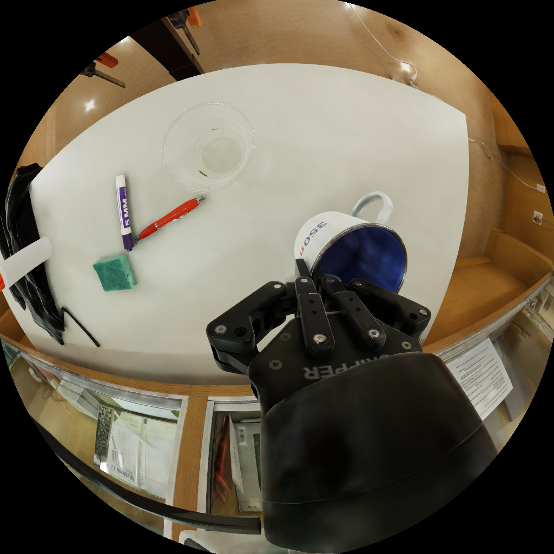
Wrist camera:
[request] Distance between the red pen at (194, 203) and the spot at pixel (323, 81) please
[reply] 9.9 inches
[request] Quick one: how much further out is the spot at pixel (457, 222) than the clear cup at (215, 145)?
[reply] 2.7 inches
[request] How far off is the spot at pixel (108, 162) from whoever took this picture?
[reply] 7.4 inches
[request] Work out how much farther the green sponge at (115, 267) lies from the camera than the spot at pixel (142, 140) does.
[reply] 2.7 inches
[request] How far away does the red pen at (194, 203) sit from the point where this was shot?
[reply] 9.1 inches
